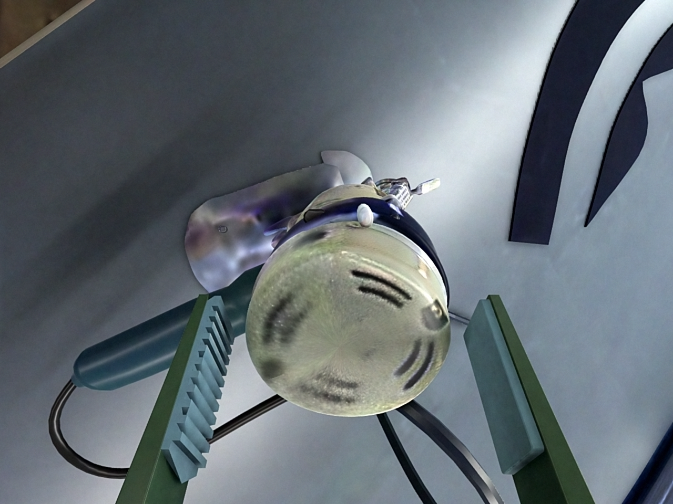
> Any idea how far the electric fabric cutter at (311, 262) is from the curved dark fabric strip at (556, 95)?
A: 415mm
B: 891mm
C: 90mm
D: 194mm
A
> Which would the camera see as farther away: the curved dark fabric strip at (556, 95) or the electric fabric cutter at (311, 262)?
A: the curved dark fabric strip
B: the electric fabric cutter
A
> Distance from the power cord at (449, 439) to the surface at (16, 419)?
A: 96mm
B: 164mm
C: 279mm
C
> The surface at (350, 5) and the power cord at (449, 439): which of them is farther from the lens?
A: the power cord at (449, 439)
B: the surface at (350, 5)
B
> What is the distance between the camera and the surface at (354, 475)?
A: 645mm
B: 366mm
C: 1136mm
B
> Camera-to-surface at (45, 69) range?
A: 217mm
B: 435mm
A
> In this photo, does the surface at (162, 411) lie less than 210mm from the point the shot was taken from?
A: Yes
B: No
A
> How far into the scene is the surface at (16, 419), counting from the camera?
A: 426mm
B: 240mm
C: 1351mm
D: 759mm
B
